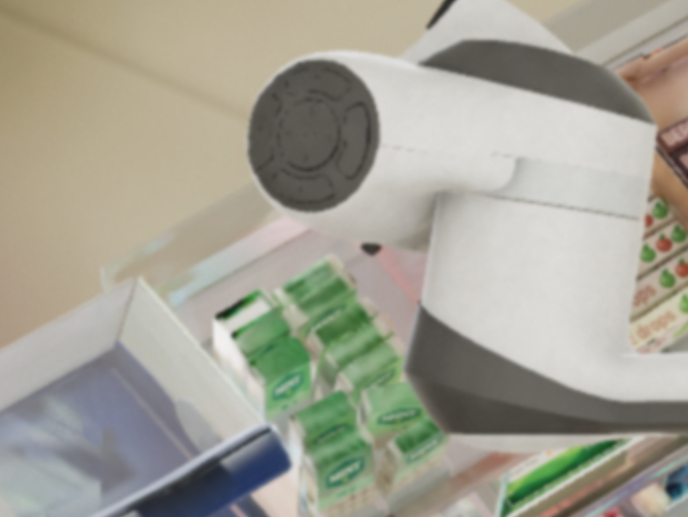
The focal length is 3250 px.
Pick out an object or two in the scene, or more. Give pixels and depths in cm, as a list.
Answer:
- candy carton (674, 65): 188.9 cm
- green mint box (397, 465): 169.3 cm

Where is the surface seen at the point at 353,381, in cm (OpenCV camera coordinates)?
(0.5, 6.4, 170.1)

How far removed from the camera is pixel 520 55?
4.830 ft

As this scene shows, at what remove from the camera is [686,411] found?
1.430 meters

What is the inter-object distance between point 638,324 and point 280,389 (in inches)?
8.25

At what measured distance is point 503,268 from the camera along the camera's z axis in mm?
1451

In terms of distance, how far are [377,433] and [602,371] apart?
29.7cm

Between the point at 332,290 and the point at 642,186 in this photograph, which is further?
the point at 332,290

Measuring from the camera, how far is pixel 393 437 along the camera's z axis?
1.736 metres

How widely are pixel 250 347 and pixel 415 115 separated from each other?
291 mm

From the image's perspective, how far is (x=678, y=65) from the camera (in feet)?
6.205

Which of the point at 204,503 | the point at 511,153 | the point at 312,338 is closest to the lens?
the point at 511,153

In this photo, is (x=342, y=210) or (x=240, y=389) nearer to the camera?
(x=342, y=210)

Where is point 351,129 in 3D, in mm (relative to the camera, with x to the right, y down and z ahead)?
(3, -57, 1444)

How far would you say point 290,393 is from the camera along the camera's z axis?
172.1 cm

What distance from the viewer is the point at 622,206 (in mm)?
1463

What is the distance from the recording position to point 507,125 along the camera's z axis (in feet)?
4.758

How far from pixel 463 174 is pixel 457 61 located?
60 mm
